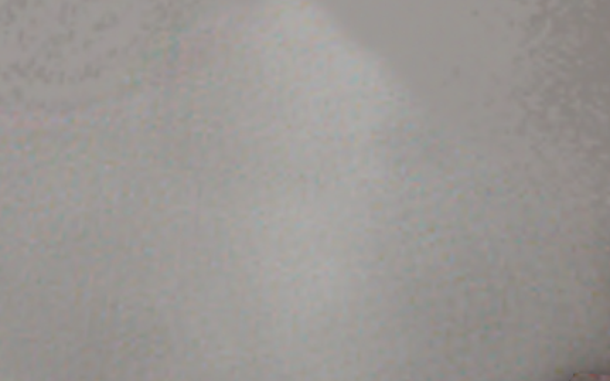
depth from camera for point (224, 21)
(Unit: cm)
22.0 cm
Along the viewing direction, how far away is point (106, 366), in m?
0.207 m
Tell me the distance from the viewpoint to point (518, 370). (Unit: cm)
20.4 cm
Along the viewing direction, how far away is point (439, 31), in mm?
218 mm
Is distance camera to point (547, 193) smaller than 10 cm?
no
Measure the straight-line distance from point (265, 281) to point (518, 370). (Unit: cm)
4.9 cm
